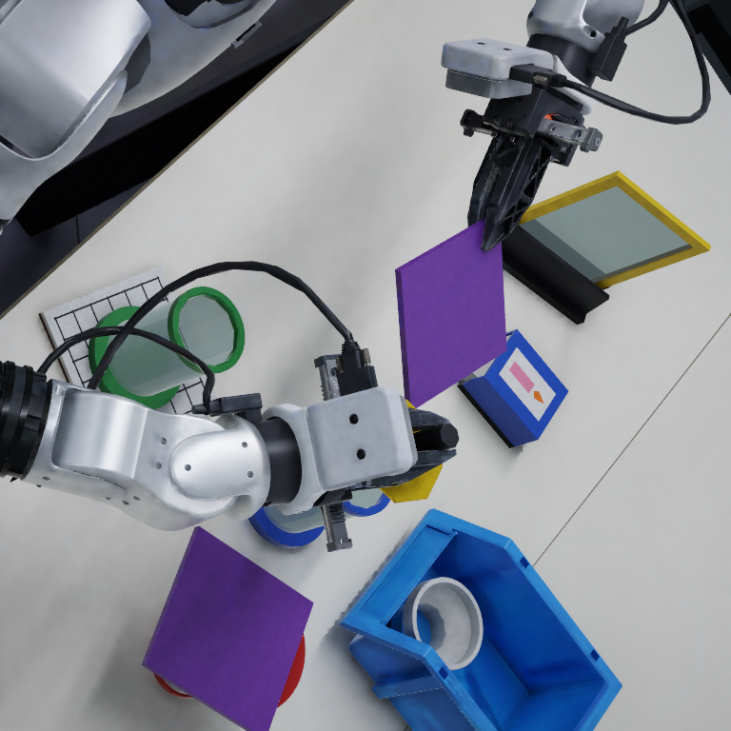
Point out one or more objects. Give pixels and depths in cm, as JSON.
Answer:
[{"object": "cover", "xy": [466, 313], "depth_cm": 156.8}, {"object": "blue box", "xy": [513, 404], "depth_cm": 179.9}]

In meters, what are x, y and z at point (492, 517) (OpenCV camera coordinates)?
(0.093, 0.111, 1.803)

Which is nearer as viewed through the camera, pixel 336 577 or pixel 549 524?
pixel 336 577

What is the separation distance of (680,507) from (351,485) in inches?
22.54

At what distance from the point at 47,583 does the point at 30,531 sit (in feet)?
0.112

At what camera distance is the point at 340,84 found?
1806 mm

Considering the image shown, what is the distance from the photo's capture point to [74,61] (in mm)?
1247

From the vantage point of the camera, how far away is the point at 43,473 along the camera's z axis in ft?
4.393

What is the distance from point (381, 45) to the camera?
1.841 meters

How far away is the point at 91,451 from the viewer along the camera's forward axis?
4.385ft

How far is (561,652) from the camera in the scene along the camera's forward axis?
1735mm

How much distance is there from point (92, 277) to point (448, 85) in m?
0.277

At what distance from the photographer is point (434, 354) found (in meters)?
1.553

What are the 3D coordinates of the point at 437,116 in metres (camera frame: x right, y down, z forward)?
(0.054, -0.187, 1.861)

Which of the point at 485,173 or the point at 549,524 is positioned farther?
the point at 549,524

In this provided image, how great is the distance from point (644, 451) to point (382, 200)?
0.986 ft

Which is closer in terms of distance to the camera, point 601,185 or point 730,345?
point 601,185

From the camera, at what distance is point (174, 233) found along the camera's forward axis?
1.677 metres
